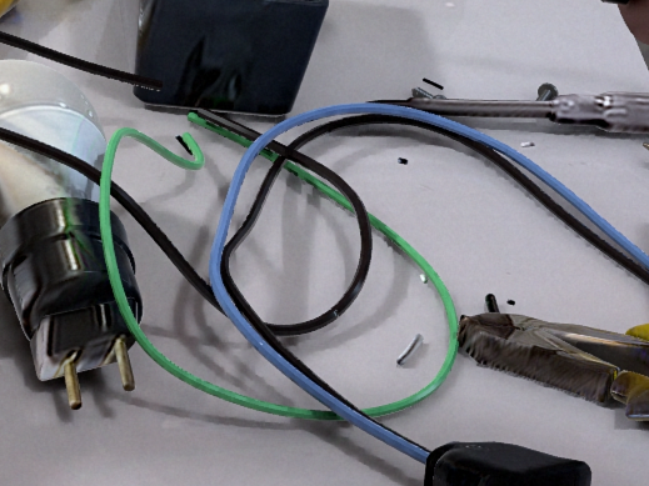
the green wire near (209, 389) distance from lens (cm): 116
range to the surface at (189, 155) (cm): 132
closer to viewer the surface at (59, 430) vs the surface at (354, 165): surface at (59, 430)
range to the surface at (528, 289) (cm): 128
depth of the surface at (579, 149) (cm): 137
